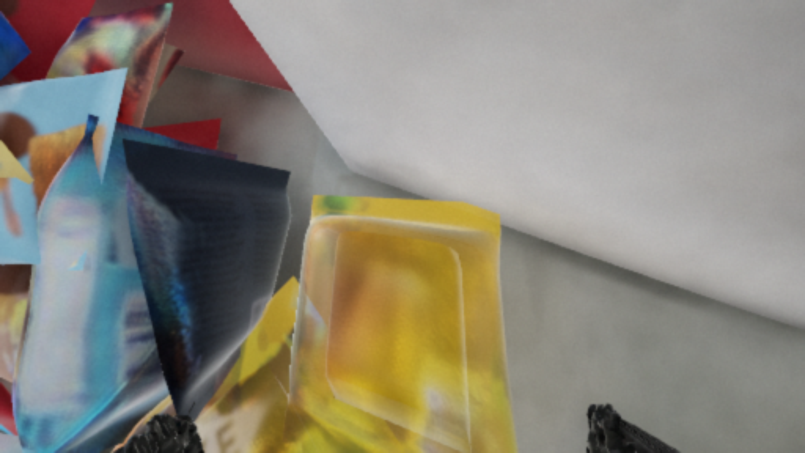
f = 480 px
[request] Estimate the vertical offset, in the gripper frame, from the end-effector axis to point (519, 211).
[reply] up 2.1cm
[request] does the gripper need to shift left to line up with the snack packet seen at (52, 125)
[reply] yep
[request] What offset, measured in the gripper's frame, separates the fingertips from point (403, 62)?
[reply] right 0.3cm / up 6.9cm / forward 3.7cm
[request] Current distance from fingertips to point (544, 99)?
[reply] 7.3cm
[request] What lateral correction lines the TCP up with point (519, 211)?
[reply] right 4.2cm
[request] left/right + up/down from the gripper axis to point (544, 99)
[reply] right 3.1cm / up 6.2cm
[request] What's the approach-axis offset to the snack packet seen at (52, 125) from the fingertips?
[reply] 6.2cm
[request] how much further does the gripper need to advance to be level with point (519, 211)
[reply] 7.6cm
